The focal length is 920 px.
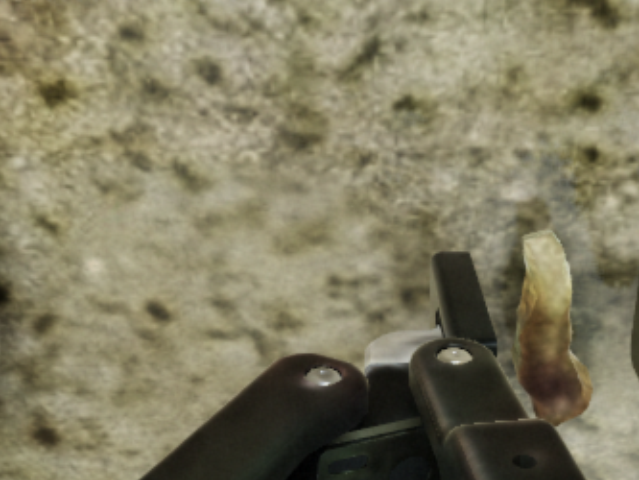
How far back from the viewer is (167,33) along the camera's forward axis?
15.5 cm

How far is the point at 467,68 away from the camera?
156mm

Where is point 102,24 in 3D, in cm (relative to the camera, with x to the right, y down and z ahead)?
(-3.6, -3.6, 15.5)

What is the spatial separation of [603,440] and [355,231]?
76 millimetres

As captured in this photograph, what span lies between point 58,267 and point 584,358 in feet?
0.352

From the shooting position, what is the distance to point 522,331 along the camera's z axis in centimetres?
17.1

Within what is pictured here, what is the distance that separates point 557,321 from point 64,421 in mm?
109

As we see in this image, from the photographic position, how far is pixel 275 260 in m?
0.179

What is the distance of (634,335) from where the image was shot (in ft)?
0.563

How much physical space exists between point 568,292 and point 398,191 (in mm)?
36

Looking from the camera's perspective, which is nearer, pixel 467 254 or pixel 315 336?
pixel 467 254

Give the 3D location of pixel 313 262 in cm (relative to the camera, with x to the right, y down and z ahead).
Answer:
(-0.1, 0.4, 17.9)

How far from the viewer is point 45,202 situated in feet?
0.573

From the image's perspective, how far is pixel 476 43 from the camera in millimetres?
153

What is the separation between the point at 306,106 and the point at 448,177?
1.15 inches

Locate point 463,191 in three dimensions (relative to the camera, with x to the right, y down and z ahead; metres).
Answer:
(0.027, -0.009, 0.169)

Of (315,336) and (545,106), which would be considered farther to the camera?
(315,336)

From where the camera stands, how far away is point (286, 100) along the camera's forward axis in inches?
6.33

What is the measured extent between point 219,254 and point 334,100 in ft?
0.130

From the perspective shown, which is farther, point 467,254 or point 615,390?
point 615,390

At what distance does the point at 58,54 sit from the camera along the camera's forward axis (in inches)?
6.23
